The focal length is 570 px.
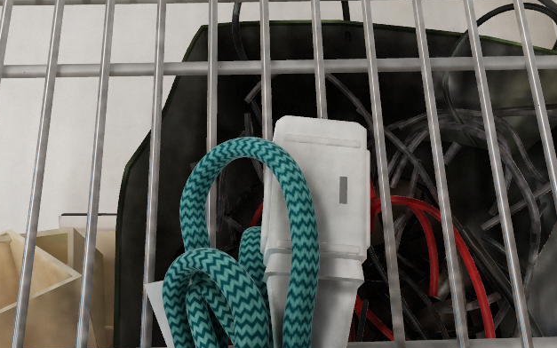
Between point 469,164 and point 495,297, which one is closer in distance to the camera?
point 495,297

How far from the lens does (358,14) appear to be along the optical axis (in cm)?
105.6

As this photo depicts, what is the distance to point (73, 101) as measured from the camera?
0.984 m

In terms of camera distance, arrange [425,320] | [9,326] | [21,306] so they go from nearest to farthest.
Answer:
[21,306]
[9,326]
[425,320]

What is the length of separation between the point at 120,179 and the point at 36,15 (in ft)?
1.199

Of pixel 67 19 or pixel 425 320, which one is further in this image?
pixel 67 19

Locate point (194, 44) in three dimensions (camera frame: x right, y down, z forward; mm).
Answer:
(-49, -75, 330)

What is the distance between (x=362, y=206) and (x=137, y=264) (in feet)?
0.626

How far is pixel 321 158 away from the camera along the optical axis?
0.496 ft

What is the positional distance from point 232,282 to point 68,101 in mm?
934

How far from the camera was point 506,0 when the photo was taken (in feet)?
3.521

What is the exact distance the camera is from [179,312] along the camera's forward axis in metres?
0.146

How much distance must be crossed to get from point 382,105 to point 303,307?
27.1 centimetres

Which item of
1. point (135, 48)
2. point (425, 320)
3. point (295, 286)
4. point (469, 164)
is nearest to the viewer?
point (295, 286)

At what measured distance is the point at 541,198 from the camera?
40.3 cm

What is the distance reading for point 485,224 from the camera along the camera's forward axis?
0.335m

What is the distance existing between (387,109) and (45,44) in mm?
825

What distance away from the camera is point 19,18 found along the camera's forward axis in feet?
3.412

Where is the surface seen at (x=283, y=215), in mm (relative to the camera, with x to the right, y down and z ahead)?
(1, 10, 144)

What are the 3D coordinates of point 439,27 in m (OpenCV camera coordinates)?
(0.295, -0.268, 1.049)

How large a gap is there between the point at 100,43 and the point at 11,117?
202 mm

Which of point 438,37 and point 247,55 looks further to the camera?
point 247,55

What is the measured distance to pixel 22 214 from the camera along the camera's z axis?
2.996 ft
